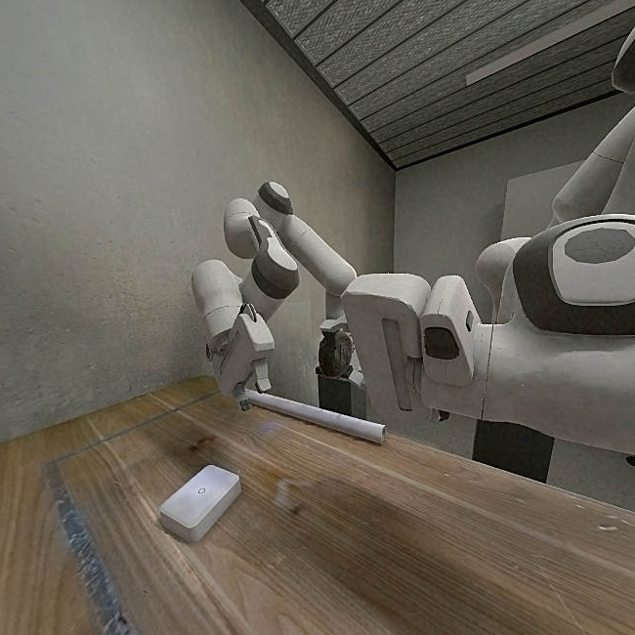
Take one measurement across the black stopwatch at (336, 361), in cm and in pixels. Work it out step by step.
True size ≈ 5.6 cm
Edges: (336, 335), (336, 377)
Size in the image = 377 - 335 = 42 px
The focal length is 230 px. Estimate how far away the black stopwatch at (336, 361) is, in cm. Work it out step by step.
Depth = focal length * true size / size in the image = 230 * 5.6 / 42 = 30.7 cm
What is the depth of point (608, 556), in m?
0.27
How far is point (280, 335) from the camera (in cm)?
135.3
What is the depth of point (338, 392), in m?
0.86
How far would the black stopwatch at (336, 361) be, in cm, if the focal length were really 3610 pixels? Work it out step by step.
Depth = focal length * true size / size in the image = 3610 * 5.6 / 42 = 481.3 cm
